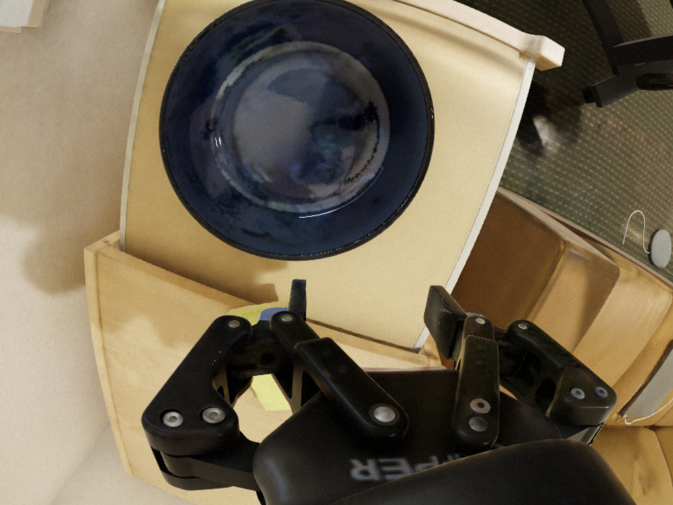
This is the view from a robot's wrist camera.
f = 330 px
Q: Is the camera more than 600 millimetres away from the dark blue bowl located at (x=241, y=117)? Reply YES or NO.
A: NO.
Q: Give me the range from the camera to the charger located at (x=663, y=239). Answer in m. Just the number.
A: 0.873
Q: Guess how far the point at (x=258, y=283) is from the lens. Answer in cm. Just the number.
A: 31.7
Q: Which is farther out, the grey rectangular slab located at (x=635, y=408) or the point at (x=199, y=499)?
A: grey rectangular slab located at (x=635, y=408)
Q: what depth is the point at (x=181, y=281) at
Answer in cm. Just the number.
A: 29.4
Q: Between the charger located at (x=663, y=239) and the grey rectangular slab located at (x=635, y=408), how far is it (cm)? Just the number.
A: 68.8
